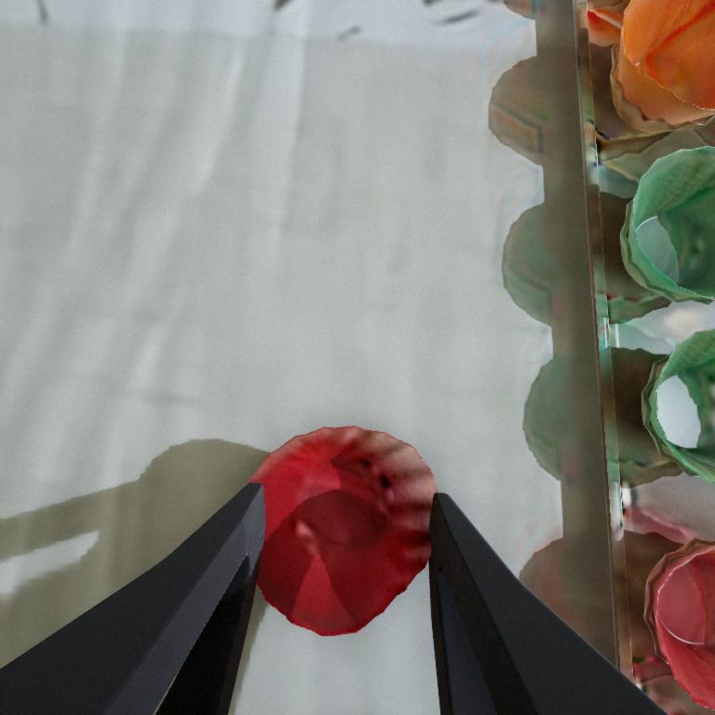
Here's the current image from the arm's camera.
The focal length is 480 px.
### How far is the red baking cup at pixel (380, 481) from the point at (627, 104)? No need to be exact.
about 13 centimeters

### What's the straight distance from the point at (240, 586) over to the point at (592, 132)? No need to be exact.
about 16 centimeters

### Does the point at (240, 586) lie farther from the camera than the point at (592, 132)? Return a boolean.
false

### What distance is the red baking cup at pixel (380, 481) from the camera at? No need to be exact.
about 13 centimeters

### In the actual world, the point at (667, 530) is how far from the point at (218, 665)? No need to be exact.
about 13 centimeters

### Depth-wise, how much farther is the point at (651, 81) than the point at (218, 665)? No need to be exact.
about 4 centimeters

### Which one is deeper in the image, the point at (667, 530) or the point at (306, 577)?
the point at (667, 530)

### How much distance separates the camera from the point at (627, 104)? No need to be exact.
about 14 centimeters

